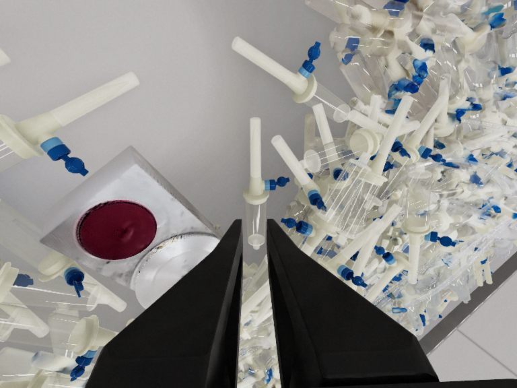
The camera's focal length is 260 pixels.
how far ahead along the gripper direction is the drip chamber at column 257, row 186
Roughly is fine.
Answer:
0.05 meters.
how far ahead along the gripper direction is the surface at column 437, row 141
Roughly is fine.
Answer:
0.11 meters.
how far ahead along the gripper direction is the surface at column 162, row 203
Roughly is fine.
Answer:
0.01 meters.
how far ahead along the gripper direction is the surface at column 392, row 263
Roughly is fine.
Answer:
0.04 meters.
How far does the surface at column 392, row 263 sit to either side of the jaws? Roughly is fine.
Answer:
Right: 0.11 meters.
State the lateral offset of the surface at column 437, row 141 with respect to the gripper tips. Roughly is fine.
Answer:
Right: 0.16 meters.
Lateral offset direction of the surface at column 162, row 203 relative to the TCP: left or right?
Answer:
Left.
